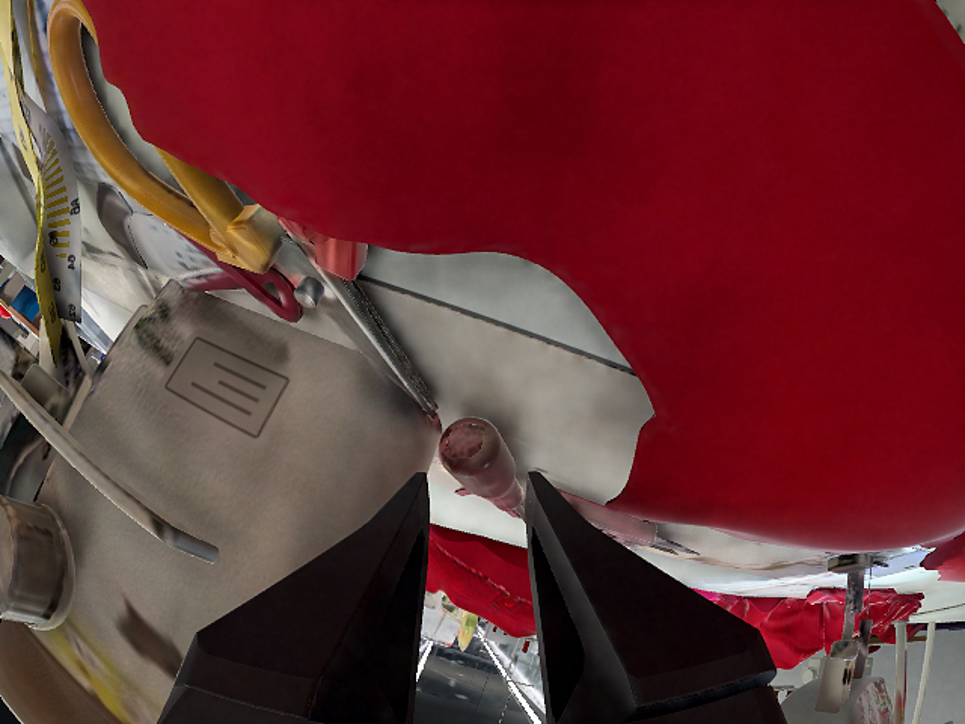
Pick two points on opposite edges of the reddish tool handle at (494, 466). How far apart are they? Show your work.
True size ~ 2.0 cm
Edge pixels: (470, 491), (509, 452)
Size in pixels = sqrt((509 - 470)**2 + (491 - 452)**2) = 55 px
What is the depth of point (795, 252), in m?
0.048
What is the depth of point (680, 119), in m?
0.042
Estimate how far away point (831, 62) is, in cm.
2.8
